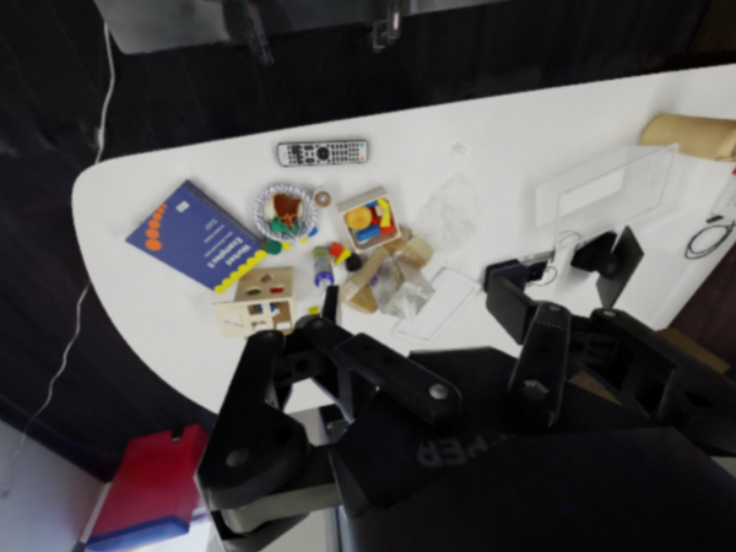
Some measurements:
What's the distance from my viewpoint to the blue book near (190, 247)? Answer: 26.0 in
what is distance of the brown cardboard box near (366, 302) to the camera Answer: 34.9 in
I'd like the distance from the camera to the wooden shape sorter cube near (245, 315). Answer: 28.2 in
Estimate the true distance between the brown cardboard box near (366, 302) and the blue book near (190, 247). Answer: 19.5 in
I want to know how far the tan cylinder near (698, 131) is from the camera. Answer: 27.1 in
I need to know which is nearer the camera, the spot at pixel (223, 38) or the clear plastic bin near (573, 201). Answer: the spot at pixel (223, 38)
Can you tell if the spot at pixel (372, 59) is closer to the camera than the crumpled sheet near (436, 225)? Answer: no
